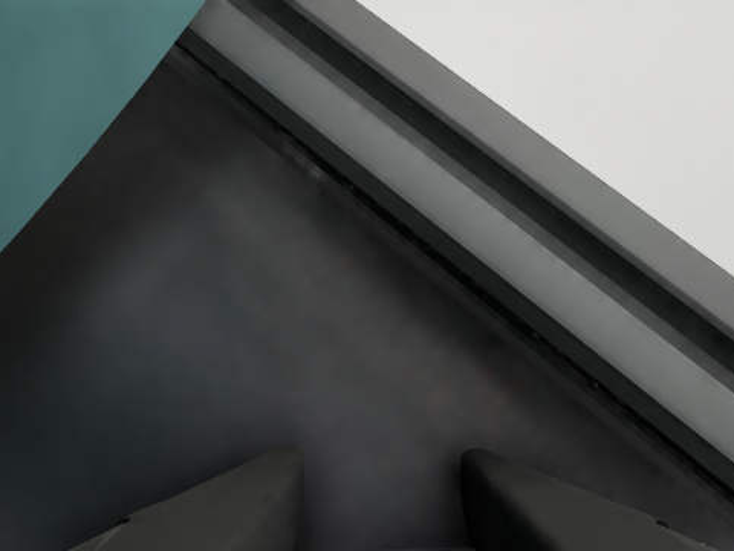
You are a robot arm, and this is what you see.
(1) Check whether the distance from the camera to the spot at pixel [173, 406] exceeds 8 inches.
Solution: no
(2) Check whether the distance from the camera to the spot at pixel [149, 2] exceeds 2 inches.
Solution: yes
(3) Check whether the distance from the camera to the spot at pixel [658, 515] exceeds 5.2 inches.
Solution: no
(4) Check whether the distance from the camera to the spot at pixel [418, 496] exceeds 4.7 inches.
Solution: no
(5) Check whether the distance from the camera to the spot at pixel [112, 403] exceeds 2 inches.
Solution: yes
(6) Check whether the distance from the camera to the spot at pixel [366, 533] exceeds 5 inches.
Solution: no
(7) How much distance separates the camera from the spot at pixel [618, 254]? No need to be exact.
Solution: Its depth is about 3 inches.
